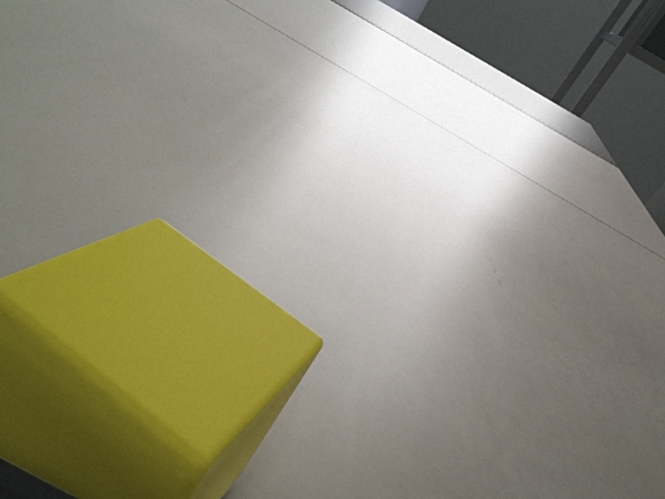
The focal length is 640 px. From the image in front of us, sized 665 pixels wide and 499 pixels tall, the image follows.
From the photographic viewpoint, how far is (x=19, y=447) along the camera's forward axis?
13.9 cm

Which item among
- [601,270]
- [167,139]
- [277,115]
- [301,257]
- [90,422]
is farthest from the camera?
[601,270]

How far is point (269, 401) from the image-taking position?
144 mm

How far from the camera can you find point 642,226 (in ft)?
2.720

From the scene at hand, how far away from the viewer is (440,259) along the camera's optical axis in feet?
1.384

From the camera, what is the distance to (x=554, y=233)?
0.605m

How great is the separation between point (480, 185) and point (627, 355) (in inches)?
8.98

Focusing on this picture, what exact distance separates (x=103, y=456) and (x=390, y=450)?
140mm

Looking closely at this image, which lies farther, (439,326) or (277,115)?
(277,115)

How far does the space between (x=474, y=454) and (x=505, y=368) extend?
8.5 centimetres

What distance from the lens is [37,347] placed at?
127 mm

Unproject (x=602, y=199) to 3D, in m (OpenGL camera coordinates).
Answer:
(0.355, 0.065, -0.847)

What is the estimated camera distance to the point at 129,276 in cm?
15.3

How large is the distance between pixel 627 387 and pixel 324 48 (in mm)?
550

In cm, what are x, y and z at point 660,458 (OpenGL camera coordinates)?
(17.5, -11.2, -34.5)

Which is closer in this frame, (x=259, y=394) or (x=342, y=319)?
(x=259, y=394)

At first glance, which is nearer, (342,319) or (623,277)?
(342,319)

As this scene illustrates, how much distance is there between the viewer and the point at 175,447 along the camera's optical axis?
0.121m

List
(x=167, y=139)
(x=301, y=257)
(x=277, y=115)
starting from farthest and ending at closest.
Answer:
(x=277, y=115)
(x=167, y=139)
(x=301, y=257)

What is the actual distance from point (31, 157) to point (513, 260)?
0.344 metres

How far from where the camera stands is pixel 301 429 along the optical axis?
23.0 centimetres

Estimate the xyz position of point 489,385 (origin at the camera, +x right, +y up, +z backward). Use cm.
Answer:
(7.9, -6.8, -32.0)

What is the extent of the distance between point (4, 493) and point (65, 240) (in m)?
0.159
